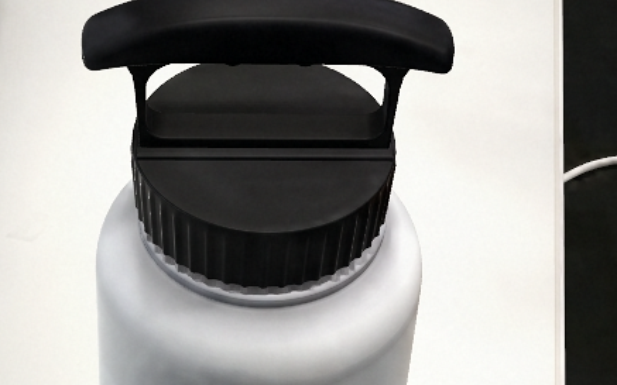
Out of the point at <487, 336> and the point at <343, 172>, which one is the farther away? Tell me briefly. That would be the point at <487, 336>.
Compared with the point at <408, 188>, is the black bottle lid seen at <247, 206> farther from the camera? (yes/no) no
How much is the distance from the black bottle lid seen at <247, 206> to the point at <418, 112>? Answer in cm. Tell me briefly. 39.3 cm or so.
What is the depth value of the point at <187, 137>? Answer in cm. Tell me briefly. It's roughly 51.3 cm from the lens.
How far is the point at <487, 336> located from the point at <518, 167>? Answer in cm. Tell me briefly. Roughly 10.1 cm in a straight line.
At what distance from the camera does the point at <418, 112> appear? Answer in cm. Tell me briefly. Close to 88.9 cm.
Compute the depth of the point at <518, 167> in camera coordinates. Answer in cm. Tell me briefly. Roughly 86.7 cm.
